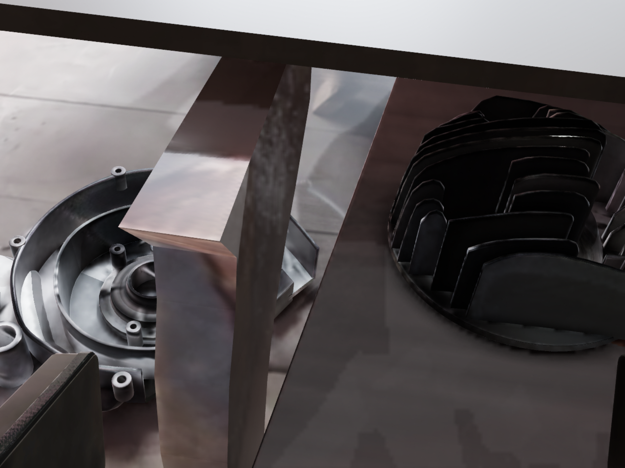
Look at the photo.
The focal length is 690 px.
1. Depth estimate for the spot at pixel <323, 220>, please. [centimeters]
76.3 centimeters.
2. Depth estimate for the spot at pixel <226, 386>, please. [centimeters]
21.1 centimeters.
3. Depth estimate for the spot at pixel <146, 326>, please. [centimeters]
60.1 centimeters.
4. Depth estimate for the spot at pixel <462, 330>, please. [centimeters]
32.9 centimeters.
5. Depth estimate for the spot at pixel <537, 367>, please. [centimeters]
31.5 centimeters.
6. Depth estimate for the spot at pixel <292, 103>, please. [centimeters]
29.7 centimeters.
